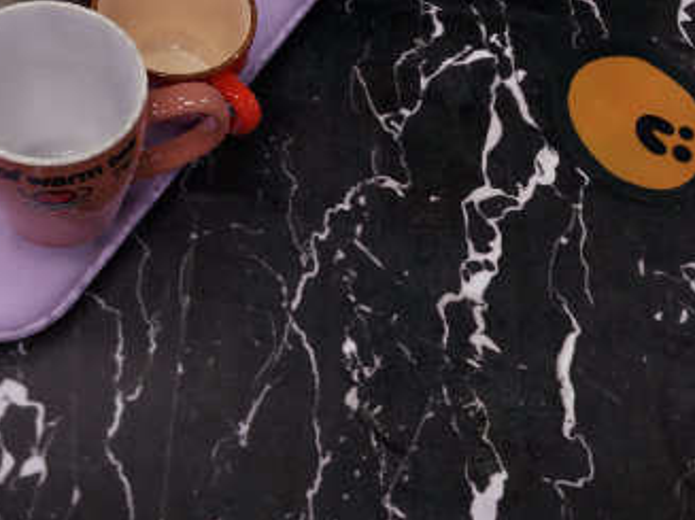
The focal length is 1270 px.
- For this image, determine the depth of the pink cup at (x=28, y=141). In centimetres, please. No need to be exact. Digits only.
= 52
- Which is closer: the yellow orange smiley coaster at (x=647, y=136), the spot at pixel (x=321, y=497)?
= spot at pixel (x=321, y=497)
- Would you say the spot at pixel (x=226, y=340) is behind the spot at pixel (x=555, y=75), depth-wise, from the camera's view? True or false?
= false
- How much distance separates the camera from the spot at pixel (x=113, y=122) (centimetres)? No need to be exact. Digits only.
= 51
